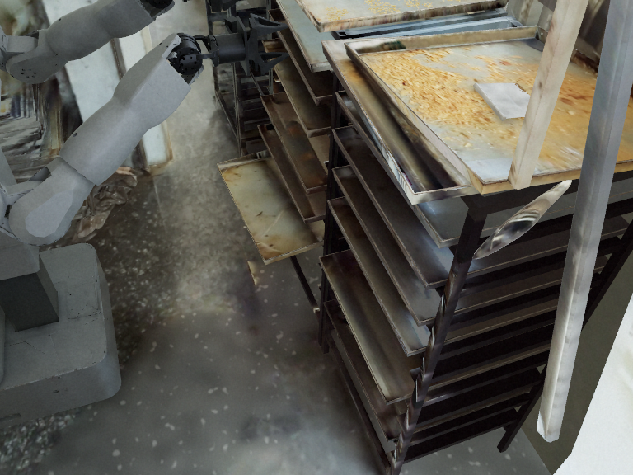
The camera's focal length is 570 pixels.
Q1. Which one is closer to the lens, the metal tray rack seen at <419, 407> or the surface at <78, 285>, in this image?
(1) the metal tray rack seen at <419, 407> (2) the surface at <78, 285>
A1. 1

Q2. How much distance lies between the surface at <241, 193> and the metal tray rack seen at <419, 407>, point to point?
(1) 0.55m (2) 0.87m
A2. 2

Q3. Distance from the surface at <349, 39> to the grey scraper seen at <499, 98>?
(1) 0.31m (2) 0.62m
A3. 1

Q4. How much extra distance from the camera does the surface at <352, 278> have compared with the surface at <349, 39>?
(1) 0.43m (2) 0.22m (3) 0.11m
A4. 1

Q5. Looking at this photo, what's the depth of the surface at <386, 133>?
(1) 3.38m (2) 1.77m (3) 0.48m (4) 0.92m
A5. 4

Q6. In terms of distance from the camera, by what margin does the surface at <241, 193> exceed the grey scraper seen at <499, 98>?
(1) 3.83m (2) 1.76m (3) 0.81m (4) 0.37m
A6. 3

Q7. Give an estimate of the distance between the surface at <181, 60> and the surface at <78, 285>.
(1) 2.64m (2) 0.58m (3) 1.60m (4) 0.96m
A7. 4

